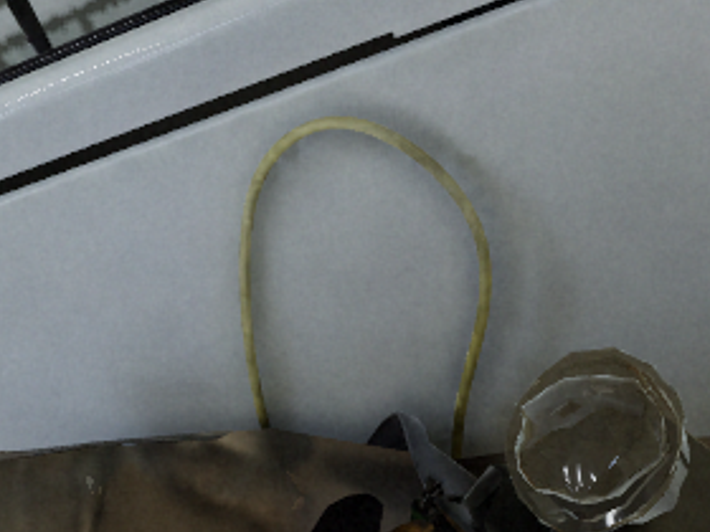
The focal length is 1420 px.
Q: How far does the camera sit from the clear round container at x=594, y=426? Reply in plain English.
A: Somewhere near 31.9 cm.
Q: How far does the camera sit from pixel x=384, y=391? Reply in plain English.
A: Somewhere near 47.5 cm.
Q: How far does the camera sit from pixel x=105, y=492? Reply in plain English.
A: Somewhere near 50.3 cm.
